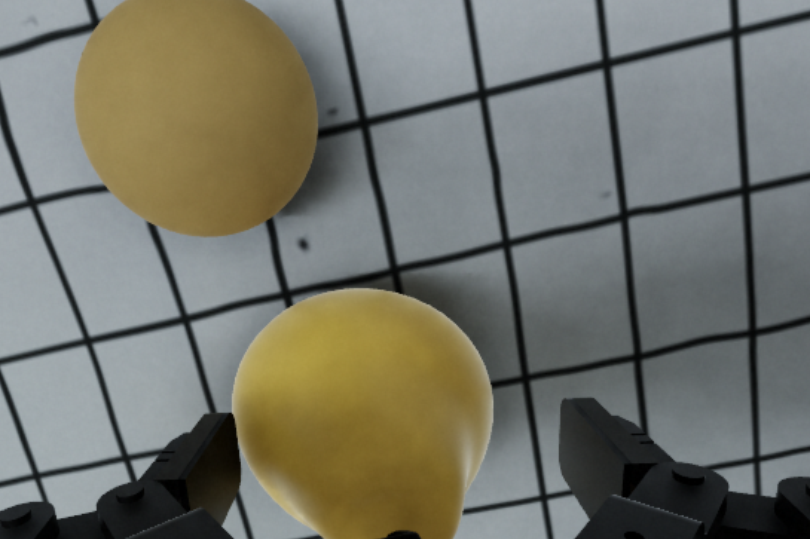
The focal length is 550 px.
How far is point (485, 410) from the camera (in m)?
0.146
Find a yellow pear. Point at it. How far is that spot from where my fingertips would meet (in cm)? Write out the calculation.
Where the fingertips would meet: at (395, 430), depth ≈ 15.1 cm
Yellow pear: at (357, 422), depth ≈ 12.0 cm
Forward = object depth - fingertip depth = 12.0 - 15.1 = -3.1 cm
Right of the fingertips ≈ -1.1 cm
Down from the fingertips ≈ -0.7 cm
Distance = sqrt(forward^2 + right^2 + down^2) = sqrt((-3.1)^2 + (-1.1)^2 + (-0.7)^2) = 3.4 cm
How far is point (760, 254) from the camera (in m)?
0.174
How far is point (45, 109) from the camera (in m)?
0.171
